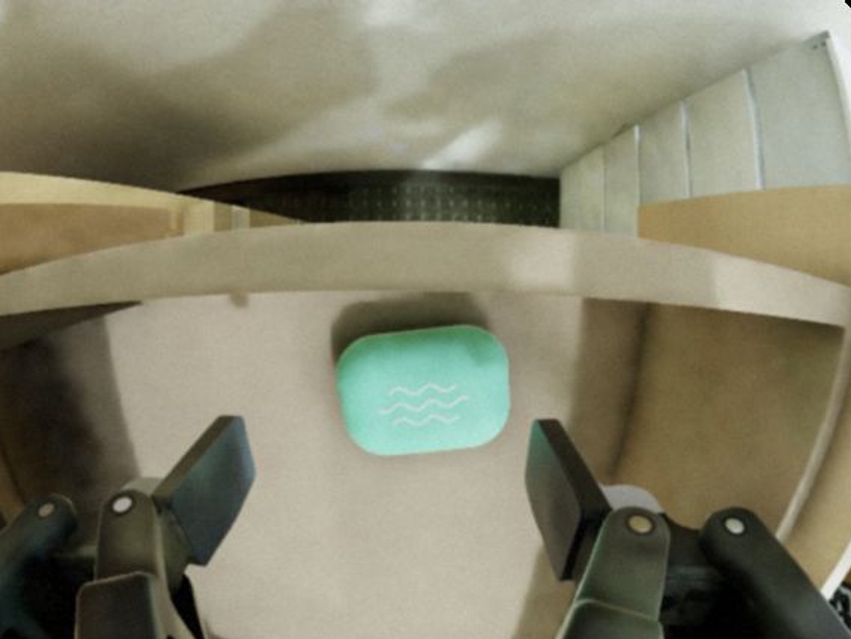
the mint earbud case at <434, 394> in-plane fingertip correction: Right: 14 millimeters; up: 4 millimeters.
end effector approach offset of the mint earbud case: 20 millimeters.
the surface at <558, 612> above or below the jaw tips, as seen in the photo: Below.
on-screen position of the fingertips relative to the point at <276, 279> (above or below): Below.
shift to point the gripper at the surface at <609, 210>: Right: 202 millimeters; up: 86 millimeters.
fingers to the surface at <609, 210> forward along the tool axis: 274 millimeters.
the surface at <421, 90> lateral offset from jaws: Right: 11 millimeters.
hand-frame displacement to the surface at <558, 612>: Right: 95 millimeters; down: 155 millimeters; forward: 33 millimeters.
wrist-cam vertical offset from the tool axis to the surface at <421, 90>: Up: 170 millimeters.
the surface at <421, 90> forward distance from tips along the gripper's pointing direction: 211 millimeters.
